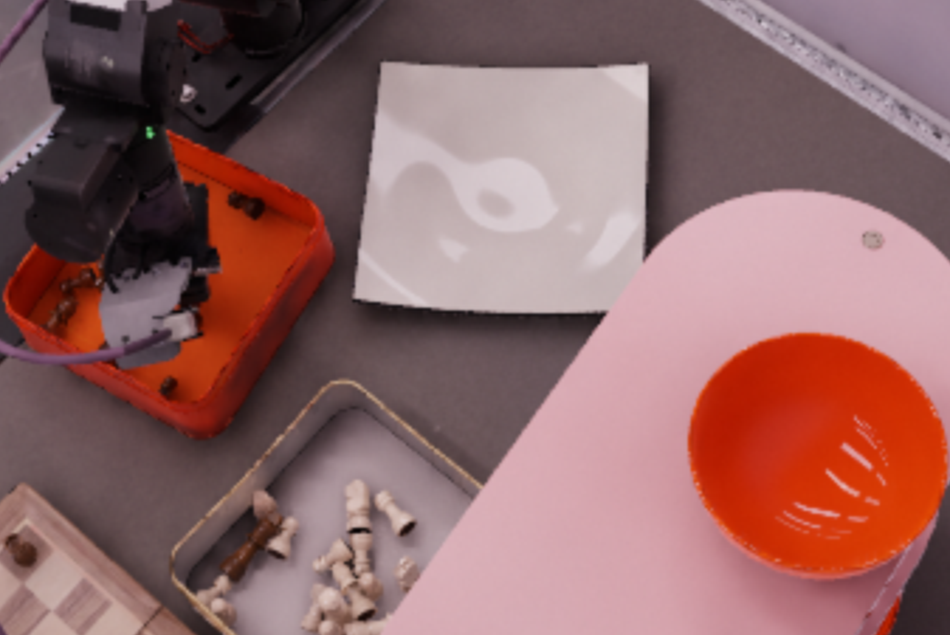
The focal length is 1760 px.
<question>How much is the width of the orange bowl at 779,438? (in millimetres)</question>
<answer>113 mm</answer>
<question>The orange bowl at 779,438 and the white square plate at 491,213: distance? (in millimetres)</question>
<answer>516 mm</answer>
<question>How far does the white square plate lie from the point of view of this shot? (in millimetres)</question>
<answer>1332 mm</answer>
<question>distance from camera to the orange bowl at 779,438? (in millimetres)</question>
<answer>834 mm</answer>
